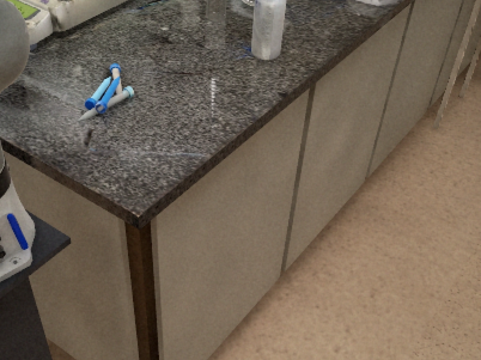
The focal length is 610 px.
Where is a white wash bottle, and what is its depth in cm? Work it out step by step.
Location: (263, 13)
Edges: (252, 24), (283, 26)
Size in the image = sqrt((283 - 252)^2 + (26 - 24)^2) = 31 px
True size: about 6.6 cm
Depth = focal length * true size / size in the image = 610 * 6.6 / 31 = 129.9 cm
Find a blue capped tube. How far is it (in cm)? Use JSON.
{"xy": [102, 105], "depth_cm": 116.4}
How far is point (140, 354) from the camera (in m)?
1.473
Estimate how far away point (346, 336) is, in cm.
196.5
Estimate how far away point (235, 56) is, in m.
1.358
